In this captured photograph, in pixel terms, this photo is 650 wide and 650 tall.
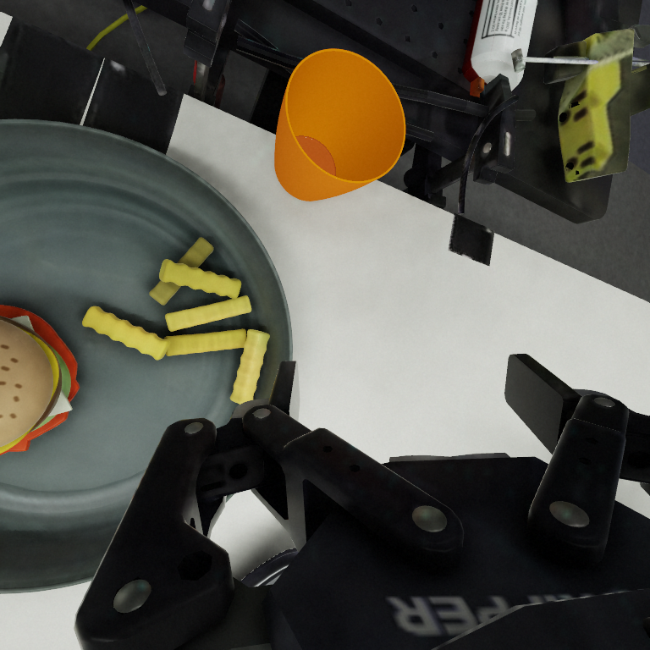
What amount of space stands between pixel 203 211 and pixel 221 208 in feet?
0.055

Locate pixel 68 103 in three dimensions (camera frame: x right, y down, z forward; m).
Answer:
(-0.161, -0.139, 0.240)

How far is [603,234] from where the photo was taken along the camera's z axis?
1.614 m

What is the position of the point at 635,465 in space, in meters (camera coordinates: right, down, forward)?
(0.087, 0.040, 0.108)

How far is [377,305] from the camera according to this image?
32.0 centimetres

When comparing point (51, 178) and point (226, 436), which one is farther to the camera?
point (51, 178)

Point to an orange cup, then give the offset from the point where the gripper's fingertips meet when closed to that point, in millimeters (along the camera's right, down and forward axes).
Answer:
(353, 126), offset (-11, -160, 105)

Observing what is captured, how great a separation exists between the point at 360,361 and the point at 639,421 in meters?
0.213

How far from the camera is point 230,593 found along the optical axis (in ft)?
0.220

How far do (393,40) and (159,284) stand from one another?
0.810 feet

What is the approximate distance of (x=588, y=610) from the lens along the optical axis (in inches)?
1.39

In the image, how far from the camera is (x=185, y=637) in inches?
2.42

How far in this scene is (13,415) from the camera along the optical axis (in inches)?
6.94

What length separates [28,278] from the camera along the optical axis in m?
0.227

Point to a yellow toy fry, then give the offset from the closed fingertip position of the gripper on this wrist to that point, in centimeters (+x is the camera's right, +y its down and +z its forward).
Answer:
(185,344), offset (-12.2, -0.5, 7.9)

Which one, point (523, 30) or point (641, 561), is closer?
point (641, 561)

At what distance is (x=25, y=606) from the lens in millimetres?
229

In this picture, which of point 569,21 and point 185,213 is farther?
point 569,21

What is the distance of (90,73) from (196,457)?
0.892 feet
